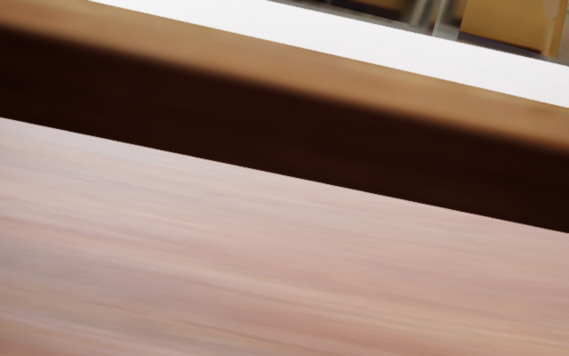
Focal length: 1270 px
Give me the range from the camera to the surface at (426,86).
935 mm, roughly.
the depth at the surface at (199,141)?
940 mm, roughly.
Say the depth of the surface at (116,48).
Estimated at 914 mm.
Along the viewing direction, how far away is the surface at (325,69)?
Estimated at 928 mm.
